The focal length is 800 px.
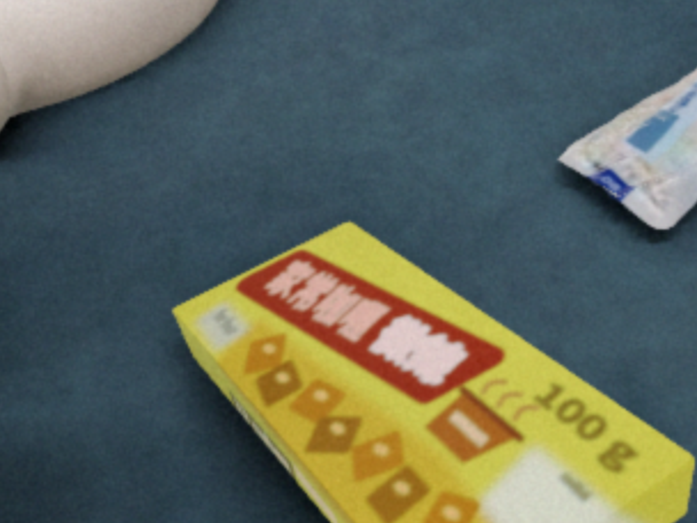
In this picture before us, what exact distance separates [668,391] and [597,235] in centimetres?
7.1

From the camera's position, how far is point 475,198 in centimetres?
32.8

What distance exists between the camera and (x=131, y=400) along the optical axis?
277 mm

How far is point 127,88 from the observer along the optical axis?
383mm

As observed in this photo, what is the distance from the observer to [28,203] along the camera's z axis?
340 mm

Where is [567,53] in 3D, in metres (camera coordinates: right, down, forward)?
(0.102, -0.096, 0.381)

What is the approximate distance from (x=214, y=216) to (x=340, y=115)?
0.077 meters

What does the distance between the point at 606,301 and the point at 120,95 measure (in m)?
0.237

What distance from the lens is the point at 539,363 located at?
21.8 centimetres

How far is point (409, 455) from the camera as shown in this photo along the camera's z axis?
20.2 cm

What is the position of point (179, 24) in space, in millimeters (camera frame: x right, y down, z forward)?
(-79, -111, 394)

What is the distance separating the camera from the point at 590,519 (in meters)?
0.177

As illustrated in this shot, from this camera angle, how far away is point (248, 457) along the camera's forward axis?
0.261 metres

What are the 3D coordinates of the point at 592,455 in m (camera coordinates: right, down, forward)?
(0.060, 0.048, 0.190)

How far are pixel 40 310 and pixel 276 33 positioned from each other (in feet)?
0.596

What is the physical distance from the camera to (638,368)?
0.897ft

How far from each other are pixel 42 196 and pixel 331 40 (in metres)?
0.154
